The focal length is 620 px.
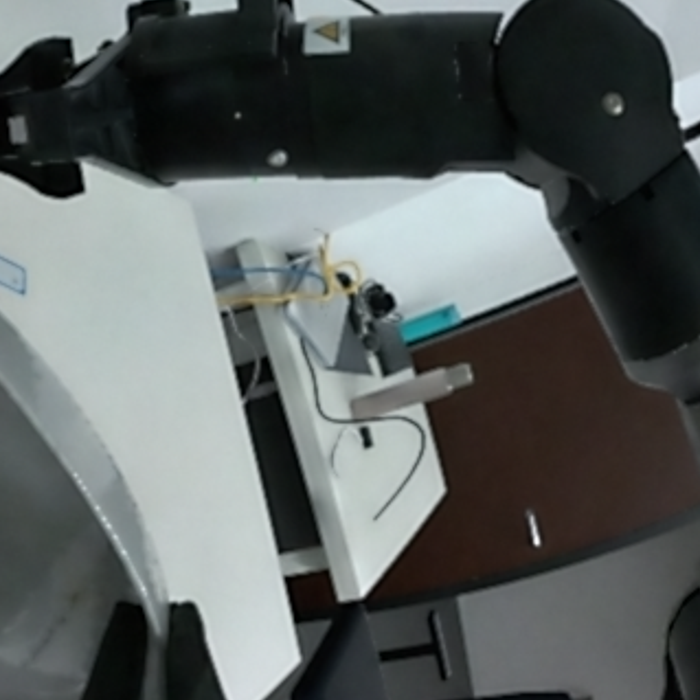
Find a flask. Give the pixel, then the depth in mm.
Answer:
(435, 380), 1125 mm

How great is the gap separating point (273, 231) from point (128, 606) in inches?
35.80

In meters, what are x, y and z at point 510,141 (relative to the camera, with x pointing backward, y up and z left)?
(-0.178, 0.060, -0.051)

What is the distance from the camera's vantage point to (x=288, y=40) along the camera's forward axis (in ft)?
0.573

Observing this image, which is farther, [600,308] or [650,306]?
[600,308]

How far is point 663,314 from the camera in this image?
17.8 centimetres

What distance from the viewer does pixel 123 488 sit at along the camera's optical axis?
3.76 inches

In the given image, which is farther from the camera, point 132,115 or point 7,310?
point 7,310

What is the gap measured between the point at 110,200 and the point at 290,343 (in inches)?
17.00

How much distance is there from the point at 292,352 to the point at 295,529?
1.102ft

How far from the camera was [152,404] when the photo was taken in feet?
1.811

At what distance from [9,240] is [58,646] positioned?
380 millimetres

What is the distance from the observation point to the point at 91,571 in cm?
11.7

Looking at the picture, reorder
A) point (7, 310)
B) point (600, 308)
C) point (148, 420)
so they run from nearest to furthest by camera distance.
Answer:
point (600, 308), point (7, 310), point (148, 420)

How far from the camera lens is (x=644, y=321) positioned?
184 millimetres

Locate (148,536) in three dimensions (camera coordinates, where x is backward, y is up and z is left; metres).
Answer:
(-0.100, -0.033, 0.033)

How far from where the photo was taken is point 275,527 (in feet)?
3.557

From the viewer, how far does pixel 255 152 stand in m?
0.187
